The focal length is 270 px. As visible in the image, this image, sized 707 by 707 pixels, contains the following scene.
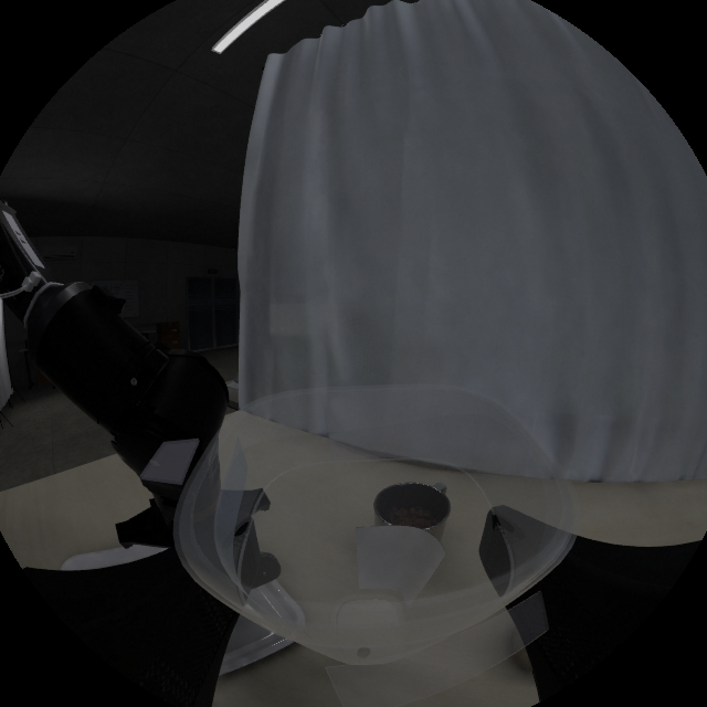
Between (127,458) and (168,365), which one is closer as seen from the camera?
(127,458)

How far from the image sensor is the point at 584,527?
222 mm

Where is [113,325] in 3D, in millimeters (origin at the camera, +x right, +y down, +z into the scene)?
(-121, -14, 99)

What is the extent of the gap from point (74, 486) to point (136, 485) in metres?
0.141

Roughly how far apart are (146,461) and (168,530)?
14.2 cm

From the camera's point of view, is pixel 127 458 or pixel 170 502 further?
pixel 170 502

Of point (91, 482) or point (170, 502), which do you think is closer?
point (170, 502)

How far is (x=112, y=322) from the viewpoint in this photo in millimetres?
99

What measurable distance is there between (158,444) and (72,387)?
0.055m

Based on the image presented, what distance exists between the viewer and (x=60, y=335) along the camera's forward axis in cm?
7.3

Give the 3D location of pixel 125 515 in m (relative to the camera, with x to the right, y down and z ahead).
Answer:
(-0.334, 0.237, 0.248)

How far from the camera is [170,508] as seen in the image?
0.126 meters

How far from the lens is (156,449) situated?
0.319ft

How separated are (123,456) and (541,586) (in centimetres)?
18.0

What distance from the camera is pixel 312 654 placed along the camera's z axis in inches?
4.98

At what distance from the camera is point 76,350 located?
0.079 m

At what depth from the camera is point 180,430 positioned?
104mm

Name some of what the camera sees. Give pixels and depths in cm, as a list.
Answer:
- clear container (394, 512): 10.7 cm
